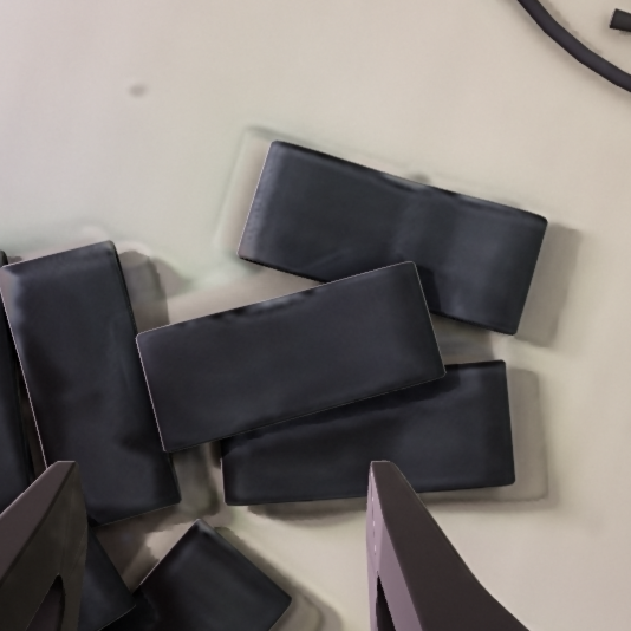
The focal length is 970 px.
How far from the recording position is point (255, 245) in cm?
19.3

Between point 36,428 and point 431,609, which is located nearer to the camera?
point 431,609

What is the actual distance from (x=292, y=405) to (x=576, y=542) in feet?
0.210

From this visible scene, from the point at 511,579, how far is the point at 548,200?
0.077 m

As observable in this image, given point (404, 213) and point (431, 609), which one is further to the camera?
point (404, 213)

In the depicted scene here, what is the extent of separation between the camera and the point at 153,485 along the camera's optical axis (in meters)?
0.190

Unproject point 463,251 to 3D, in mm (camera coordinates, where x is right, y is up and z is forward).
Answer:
(30, 13, 195)

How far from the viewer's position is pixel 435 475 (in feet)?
0.633

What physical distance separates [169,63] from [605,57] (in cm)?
9.2

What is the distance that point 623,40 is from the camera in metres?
0.205

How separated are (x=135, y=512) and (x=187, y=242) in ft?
0.180

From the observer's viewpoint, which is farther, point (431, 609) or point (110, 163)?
point (110, 163)

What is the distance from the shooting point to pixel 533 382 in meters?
0.200

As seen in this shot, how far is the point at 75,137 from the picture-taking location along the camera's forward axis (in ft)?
0.656

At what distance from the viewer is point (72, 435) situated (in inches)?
7.52

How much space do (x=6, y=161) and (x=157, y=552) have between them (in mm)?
86

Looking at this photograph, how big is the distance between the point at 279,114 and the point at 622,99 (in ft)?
0.235

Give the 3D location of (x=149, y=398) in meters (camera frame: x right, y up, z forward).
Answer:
(-0.033, -0.016, 0.192)

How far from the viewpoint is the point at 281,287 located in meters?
0.200

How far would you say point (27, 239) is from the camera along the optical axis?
0.651 ft

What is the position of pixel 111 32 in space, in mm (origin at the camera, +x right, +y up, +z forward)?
(-43, 60, 201)
